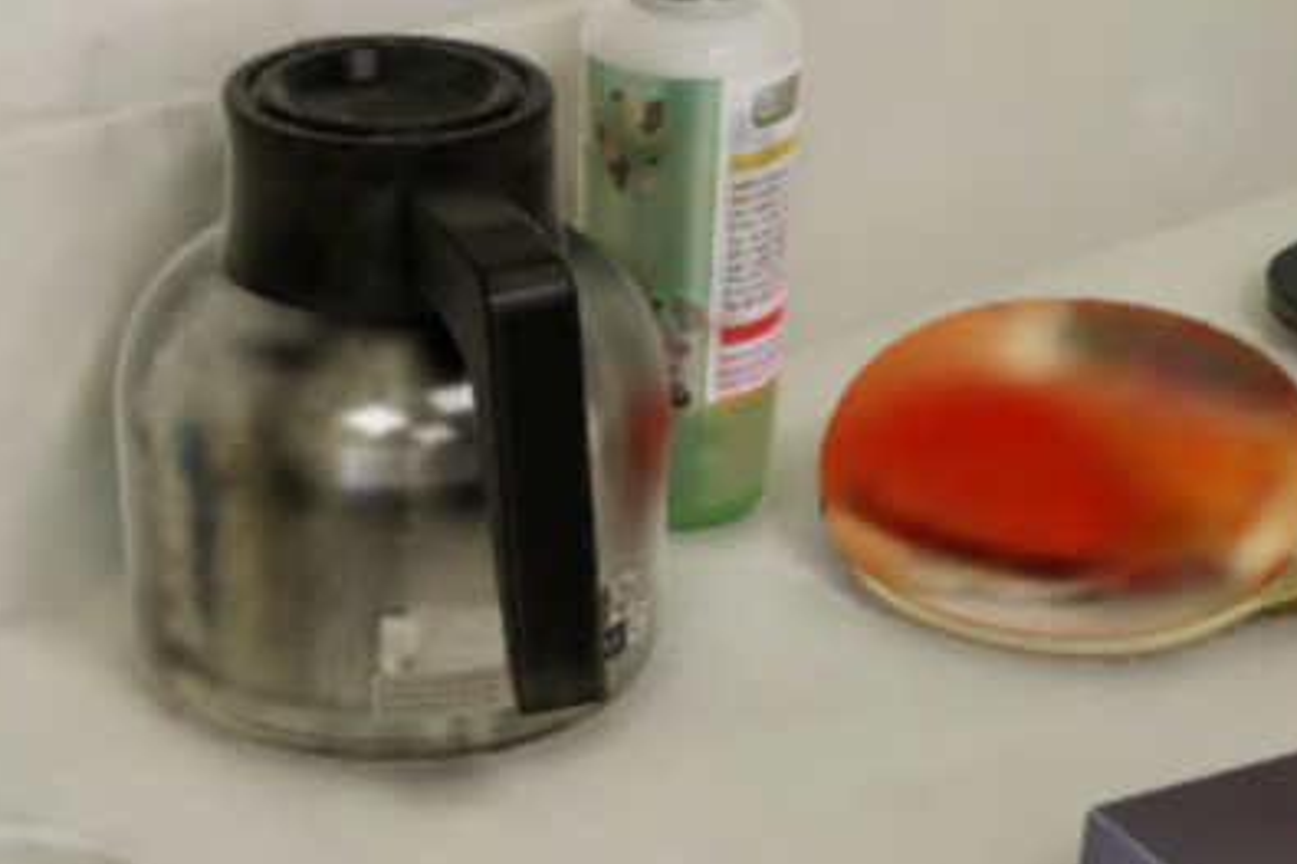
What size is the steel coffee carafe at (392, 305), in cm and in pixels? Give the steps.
True size ≈ 20.9 cm
Edges: (392, 33), (392, 764)
Size in pixels = 764 - 33 = 731 px
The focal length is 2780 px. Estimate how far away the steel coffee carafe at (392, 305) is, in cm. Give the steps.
Distance = focal length · true size / size in pixels = 2780 · 20.9 / 731 = 79.5 cm
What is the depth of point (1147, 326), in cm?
92.1
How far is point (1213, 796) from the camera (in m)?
0.665
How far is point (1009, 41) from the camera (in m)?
1.038
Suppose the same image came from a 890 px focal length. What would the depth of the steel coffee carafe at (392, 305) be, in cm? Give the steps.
Distance = focal length · true size / size in pixels = 890 · 20.9 / 731 = 25.4 cm
